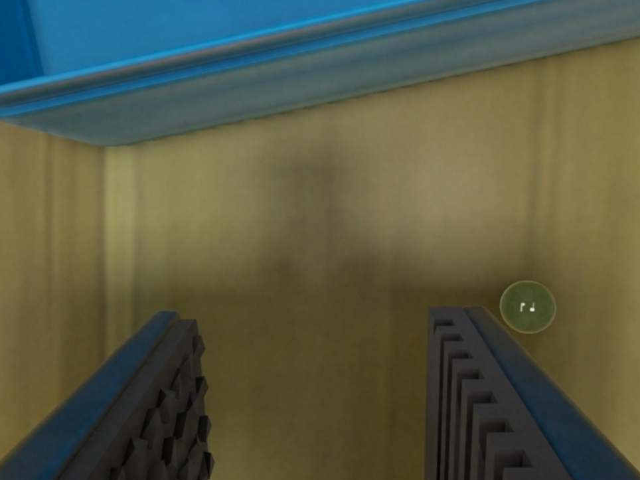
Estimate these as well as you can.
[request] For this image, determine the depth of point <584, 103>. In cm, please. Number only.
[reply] 15.0
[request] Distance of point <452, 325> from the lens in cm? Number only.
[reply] 6.0
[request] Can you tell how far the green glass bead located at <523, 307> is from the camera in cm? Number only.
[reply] 14.1
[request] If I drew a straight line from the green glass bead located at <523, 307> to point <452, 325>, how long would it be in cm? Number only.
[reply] 9.0
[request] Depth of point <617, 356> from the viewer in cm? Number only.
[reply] 15.4
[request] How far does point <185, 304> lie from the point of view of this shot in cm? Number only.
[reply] 15.9
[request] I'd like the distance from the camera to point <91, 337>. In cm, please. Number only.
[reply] 16.1
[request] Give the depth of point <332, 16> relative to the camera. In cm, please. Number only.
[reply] 9.0
